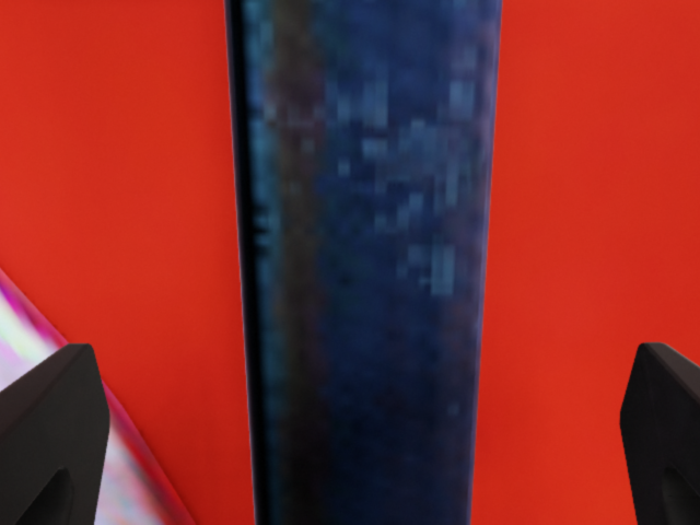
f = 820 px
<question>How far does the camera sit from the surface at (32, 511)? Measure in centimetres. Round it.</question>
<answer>9 cm.</answer>
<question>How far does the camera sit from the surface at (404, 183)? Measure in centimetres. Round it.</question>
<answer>10 cm.</answer>
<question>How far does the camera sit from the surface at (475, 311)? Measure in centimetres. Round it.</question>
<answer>11 cm.</answer>
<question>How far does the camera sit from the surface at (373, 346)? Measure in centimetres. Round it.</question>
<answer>11 cm.</answer>
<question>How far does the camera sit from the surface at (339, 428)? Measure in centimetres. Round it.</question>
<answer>12 cm.</answer>
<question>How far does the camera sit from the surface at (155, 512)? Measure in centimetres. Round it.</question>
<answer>21 cm.</answer>
